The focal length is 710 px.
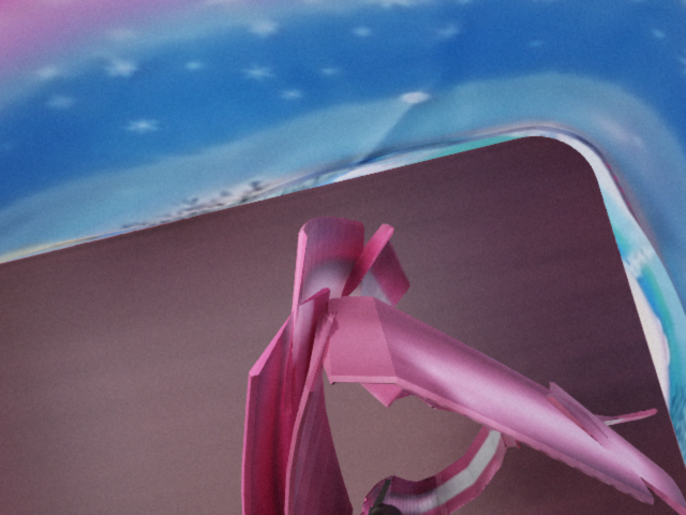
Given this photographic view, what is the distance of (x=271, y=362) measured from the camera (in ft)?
0.240

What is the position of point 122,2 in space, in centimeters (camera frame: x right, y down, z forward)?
(-9.8, -11.3, 31.6)

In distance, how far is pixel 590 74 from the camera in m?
0.450

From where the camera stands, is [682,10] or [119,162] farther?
[119,162]

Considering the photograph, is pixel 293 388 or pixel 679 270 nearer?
pixel 293 388

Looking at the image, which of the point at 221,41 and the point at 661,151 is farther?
the point at 661,151

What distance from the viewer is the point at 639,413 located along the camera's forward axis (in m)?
0.119

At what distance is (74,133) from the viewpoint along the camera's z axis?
40.4 centimetres

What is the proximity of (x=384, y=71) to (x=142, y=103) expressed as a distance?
0.141 meters

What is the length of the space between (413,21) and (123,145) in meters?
0.189

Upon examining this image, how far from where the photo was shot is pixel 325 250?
0.331 feet

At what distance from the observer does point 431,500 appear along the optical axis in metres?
0.360

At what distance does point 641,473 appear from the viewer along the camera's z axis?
3.27 inches

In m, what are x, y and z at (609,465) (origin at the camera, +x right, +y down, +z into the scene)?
(0.029, 0.023, 0.078)

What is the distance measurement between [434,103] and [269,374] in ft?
1.433

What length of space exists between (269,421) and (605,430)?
4.6 centimetres

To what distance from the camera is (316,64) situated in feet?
1.320
